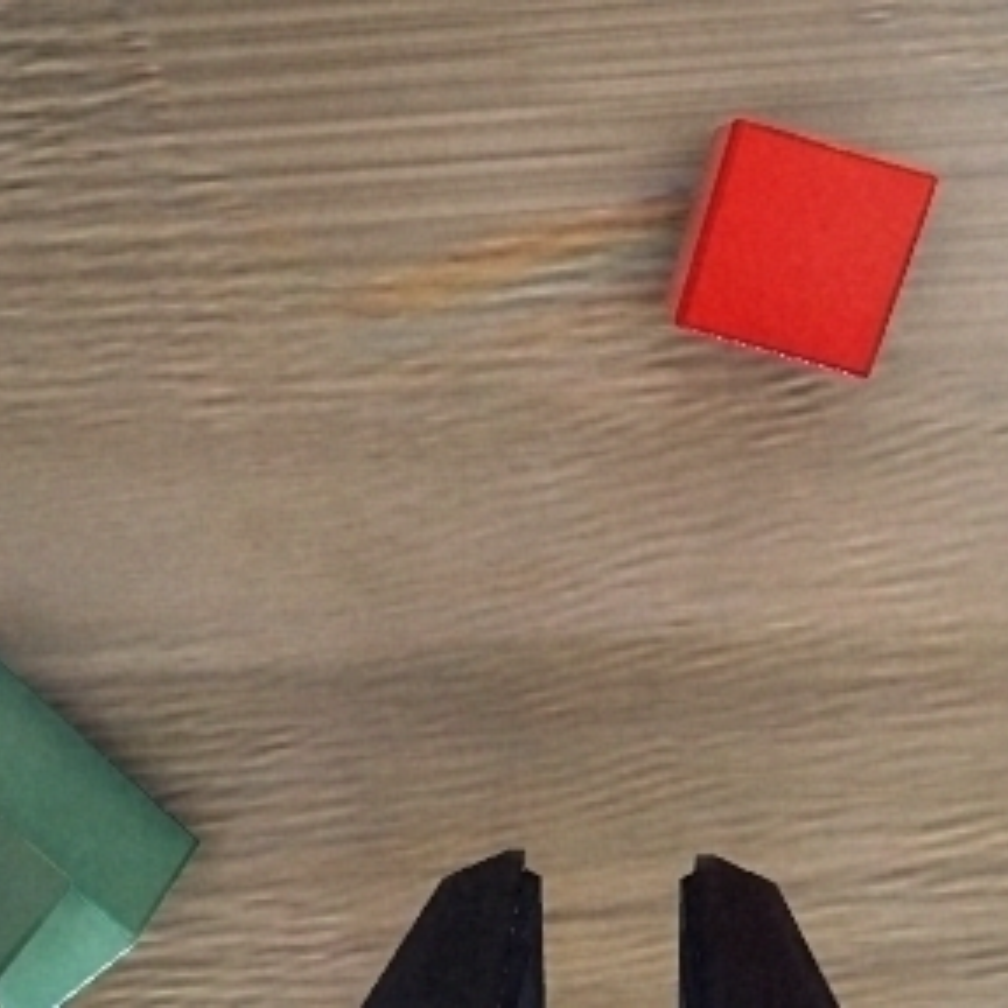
breadth of the red cube at pixel (834,281) ... 0.03 meters
camera range to the red cube at pixel (834,281) ... 0.15 meters
